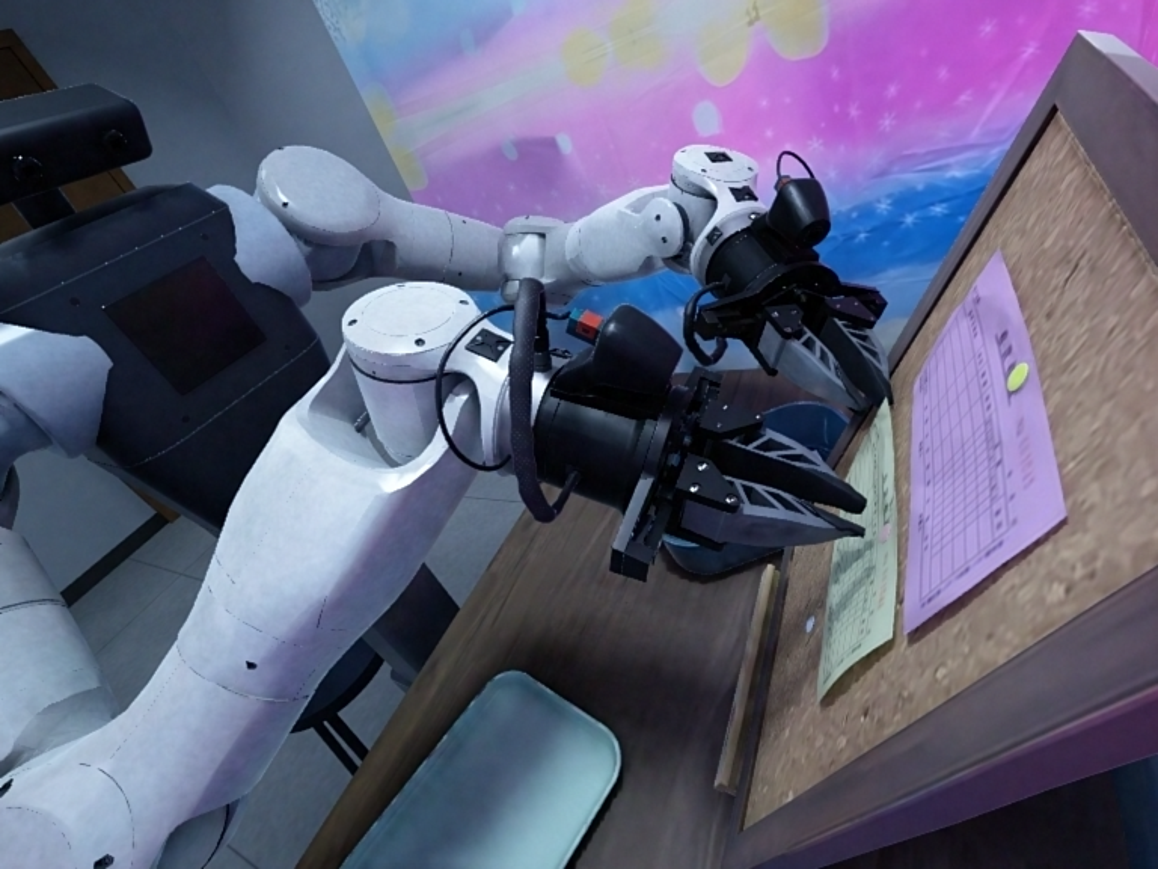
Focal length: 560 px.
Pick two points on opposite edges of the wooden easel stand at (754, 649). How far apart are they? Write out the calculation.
Actual span ~ 18.9 cm
Edge pixels: (725, 790), (773, 565)
Span in pixels = sqrt((773 - 725)**2 + (790 - 565)**2) = 230 px
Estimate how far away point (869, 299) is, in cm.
41.8
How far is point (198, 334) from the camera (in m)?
0.467
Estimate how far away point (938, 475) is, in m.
0.242
